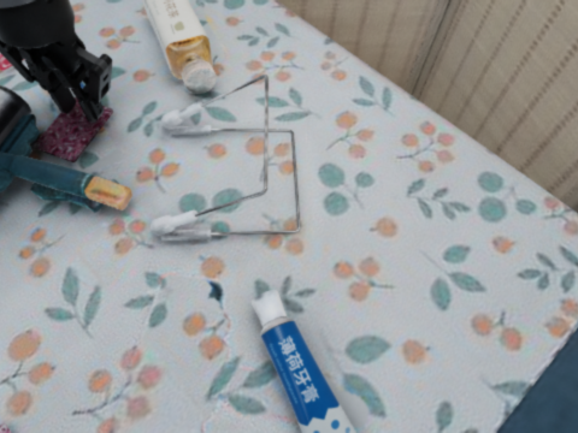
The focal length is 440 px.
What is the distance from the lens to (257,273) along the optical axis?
0.458 m

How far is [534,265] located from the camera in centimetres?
47.2

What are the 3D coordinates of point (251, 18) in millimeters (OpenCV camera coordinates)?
(-56, -293, 651)

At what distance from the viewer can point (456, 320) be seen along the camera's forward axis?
1.448ft

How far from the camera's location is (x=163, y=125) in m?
0.548

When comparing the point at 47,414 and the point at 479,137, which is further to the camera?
the point at 479,137

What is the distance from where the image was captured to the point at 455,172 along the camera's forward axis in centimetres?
52.8

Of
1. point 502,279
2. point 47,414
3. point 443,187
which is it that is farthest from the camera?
point 443,187

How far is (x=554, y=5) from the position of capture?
0.642 meters

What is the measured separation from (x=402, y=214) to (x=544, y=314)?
0.565 feet

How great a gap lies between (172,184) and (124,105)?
5.59 inches

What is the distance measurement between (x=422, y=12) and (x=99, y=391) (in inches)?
34.88

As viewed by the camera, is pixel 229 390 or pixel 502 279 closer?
pixel 229 390

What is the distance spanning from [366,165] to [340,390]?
25.7cm

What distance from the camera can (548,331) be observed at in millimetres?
438

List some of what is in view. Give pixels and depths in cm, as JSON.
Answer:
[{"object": "amber drink bottle", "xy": [194, 41], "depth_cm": 54.8}, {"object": "bent metal wires", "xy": [174, 119], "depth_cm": 52.2}, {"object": "pink card", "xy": [78, 129], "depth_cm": 53.3}]

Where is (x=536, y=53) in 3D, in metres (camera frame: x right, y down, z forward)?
(0.387, -0.255, 0.691)

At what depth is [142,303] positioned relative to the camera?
438 millimetres
